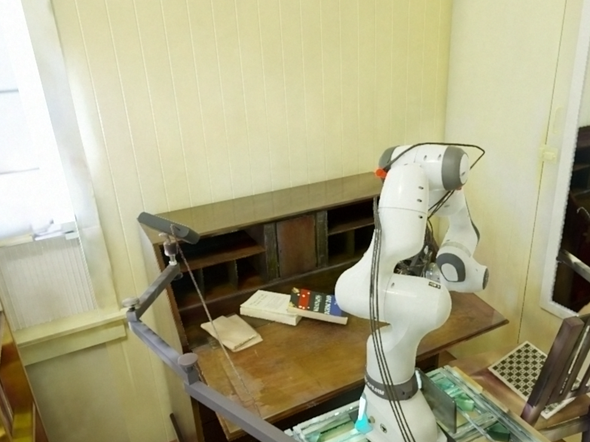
Along the camera's viewing axis, the cabinet door @ (294, 248) is 1.84 m out.
From the viewpoint of this photo, the white book @ (279, 306) is 1.63 m away.
Between the beige folded paper @ (227, 324) and the point at (329, 391), the object deeper in the scene is the beige folded paper @ (227, 324).
